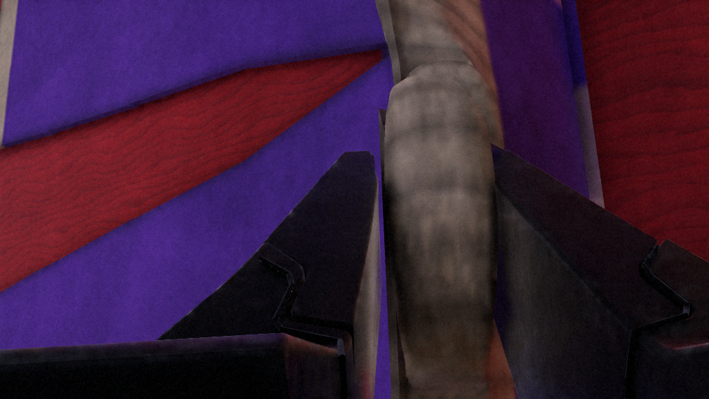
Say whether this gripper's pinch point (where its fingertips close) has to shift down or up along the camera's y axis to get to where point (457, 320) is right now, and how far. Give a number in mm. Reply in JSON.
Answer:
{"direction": "down", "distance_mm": 17}

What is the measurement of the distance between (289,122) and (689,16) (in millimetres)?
145

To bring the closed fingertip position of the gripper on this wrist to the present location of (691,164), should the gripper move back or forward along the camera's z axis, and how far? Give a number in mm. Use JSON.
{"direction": "forward", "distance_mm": 81}

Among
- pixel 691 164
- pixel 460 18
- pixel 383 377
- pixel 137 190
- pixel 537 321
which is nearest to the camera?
pixel 537 321

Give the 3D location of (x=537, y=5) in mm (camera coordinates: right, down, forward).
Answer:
(42, -44, 180)

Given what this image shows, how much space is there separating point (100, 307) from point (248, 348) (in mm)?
334

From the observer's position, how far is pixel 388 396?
23.5 centimetres

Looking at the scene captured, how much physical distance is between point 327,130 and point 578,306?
206 mm

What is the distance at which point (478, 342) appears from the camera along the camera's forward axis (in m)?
0.094

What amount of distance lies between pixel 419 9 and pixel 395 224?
5.0 cm

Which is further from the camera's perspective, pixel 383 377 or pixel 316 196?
pixel 383 377

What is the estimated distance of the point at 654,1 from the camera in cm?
20.6

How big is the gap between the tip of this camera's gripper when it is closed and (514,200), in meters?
0.024

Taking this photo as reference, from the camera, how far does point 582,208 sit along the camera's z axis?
0.085 metres

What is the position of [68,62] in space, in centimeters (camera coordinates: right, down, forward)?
(-14.8, -7.1, 41.1)

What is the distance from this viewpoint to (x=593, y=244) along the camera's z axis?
0.077 metres

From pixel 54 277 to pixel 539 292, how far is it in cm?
34.2

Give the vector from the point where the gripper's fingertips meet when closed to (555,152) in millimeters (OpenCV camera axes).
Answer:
(32, -7, 57)

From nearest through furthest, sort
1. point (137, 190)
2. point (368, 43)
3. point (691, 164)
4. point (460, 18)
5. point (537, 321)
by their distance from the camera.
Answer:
point (537, 321) → point (460, 18) → point (691, 164) → point (368, 43) → point (137, 190)

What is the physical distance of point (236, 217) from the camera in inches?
11.72

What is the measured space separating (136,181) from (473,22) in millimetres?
241

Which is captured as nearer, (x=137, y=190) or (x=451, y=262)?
(x=451, y=262)

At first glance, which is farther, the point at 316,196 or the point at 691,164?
the point at 691,164

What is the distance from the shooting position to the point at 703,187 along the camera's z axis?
190mm

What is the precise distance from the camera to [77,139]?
1.310 feet

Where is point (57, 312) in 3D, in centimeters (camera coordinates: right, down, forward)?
(-14.0, 5.3, 37.4)

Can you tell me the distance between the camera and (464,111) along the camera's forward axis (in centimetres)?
9.5
